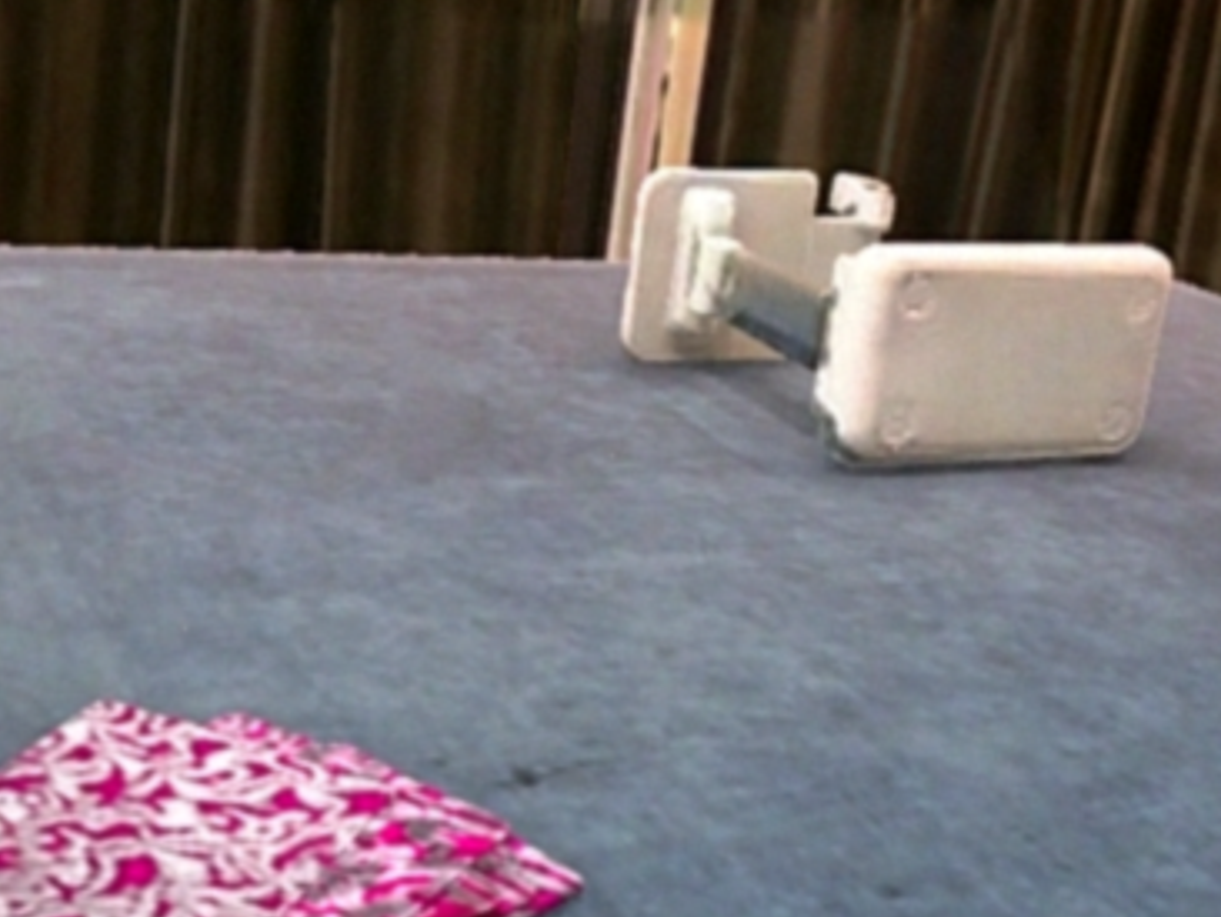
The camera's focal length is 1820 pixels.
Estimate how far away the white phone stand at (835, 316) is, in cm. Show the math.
Physical size ≈ 15.8 cm
Edge pixels: (630, 266), (1146, 392)
Size in the image = √((1146 - 630)² + (392 - 266)²) = 531 px
Depth = focal length · physical size / size in the image = 1820 · 15.8 / 531 = 54.2 cm
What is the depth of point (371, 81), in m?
1.068
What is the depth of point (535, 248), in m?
1.148
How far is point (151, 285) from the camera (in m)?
0.629
